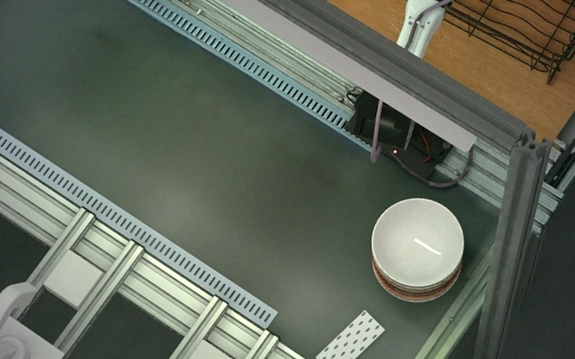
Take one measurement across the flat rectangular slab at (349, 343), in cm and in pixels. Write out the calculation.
Actual size: about 5.2 cm
Edge pixels: (340, 333), (360, 354)
Size in pixels = sqrt((360 - 340)^2 + (354 - 333)^2) = 29 px
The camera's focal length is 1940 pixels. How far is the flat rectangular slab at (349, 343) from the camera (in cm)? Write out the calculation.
Distance from the camera = focal length * actual size / size in pixels = 1940 * 5.2 / 29 = 347.9 cm
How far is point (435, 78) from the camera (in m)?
2.55
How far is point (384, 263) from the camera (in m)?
3.39
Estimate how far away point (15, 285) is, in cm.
327.5
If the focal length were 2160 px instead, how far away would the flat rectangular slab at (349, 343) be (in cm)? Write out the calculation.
Distance from the camera = focal length * actual size / size in pixels = 2160 * 5.2 / 29 = 387.3 cm
